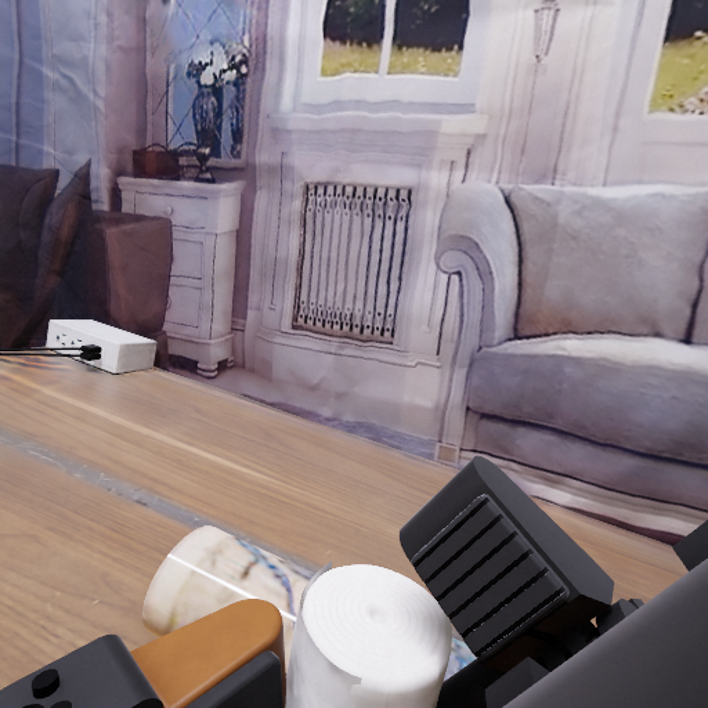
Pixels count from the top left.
Prompt: Find the depth of the white power outlet box seen at (126, 350). (Unit: inches)
Response: 25.0

Prompt: Find the depth of the point at (628, 184). (Unit: inches)
Response: 18.3

Prompt: Find the depth of the point at (353, 624). (Unit: inches)
Response: 3.7

Prompt: Find the depth of the point at (487, 385). (Unit: inches)
Response: 21.2

Prompt: Find the depth of the point at (629, 545). (Unit: inches)
Response: 18.7

Prompt: Find the depth of the point at (506, 681). (Unit: inches)
Response: 1.4

Prompt: Depth to the point at (158, 541), please. (Unit: inches)
Response: 12.8

Prompt: How far do you reckon the point at (253, 217) is from the white power outlet box seen at (126, 350) in inches?
Response: 10.1

